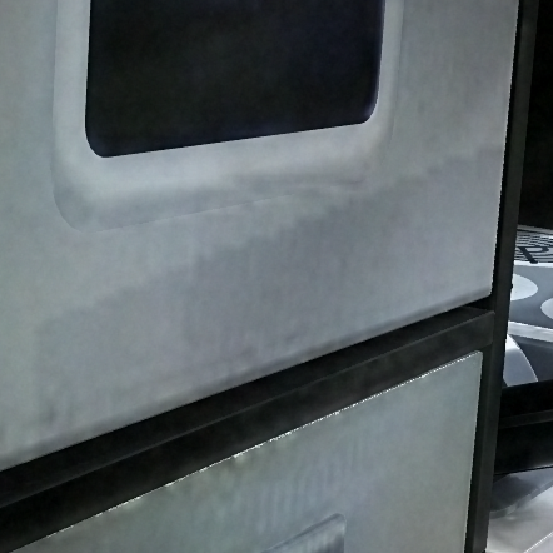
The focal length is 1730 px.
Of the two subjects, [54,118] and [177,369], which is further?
[177,369]

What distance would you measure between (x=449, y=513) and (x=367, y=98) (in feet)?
0.479

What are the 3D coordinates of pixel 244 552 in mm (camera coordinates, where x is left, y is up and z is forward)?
(7, -64, 402)

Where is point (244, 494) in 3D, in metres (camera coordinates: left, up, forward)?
(0.007, -0.050, 0.397)

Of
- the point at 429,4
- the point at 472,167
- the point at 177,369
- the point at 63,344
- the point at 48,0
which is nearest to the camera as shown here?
the point at 48,0

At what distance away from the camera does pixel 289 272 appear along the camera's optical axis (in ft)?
1.297

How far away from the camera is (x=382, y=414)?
454mm

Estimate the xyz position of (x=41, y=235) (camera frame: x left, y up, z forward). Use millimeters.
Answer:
(43, 7, 314)

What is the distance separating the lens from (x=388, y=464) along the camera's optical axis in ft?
1.515

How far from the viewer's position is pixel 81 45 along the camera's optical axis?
0.315 metres

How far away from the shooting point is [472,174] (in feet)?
1.555

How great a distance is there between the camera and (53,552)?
33.6cm

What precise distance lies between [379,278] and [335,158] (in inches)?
1.69

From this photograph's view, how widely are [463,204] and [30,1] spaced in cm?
19.7

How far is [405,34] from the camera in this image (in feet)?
1.398

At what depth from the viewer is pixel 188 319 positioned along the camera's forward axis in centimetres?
36.1

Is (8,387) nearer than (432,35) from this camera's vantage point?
Yes

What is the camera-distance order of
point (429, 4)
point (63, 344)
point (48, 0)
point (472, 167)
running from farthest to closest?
point (472, 167), point (429, 4), point (63, 344), point (48, 0)

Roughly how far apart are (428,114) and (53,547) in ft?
0.543

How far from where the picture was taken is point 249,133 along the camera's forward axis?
37.0cm

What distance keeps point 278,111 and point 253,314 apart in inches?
1.78

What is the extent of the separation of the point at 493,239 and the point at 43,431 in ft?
0.669

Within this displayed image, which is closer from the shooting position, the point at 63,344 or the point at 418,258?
the point at 63,344
